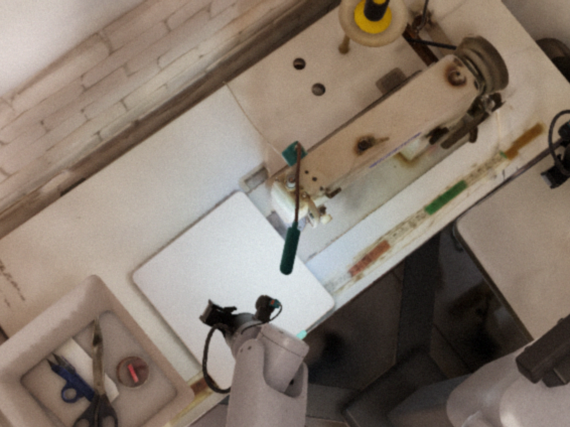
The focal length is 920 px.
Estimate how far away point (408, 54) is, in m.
1.90
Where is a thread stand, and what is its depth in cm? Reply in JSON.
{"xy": [377, 38], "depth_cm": 168.9}
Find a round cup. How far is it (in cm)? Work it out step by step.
Location: (126, 381)
Edge pixels: (115, 372), (149, 372)
Span in pixels = 149 - 115 = 34 px
True span ≈ 6.3 cm
Depth = focal length · true span / span in pixels = 920 · 6.3 / 34 = 170.5 cm
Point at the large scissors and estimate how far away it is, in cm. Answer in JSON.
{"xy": [99, 353], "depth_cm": 167.5}
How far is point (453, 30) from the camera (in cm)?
191.8
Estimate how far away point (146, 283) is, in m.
1.75
